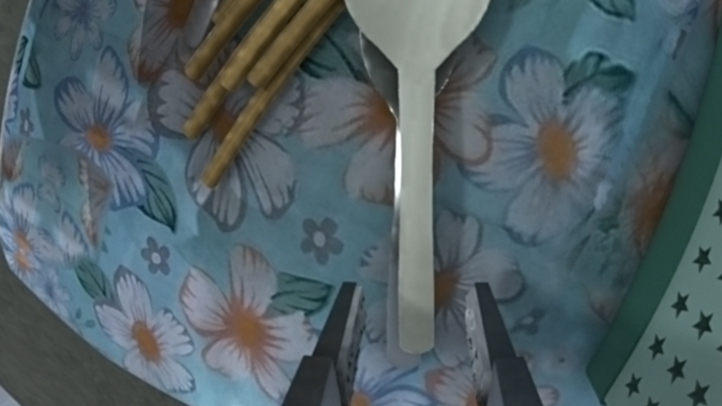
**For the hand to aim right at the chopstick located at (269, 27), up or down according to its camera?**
Up.

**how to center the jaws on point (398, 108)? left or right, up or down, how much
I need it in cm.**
Left 0.6cm, up 5.7cm.

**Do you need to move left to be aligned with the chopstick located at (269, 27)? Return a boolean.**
True

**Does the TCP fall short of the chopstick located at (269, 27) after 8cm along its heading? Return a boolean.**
False

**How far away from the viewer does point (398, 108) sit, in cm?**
14.4cm.

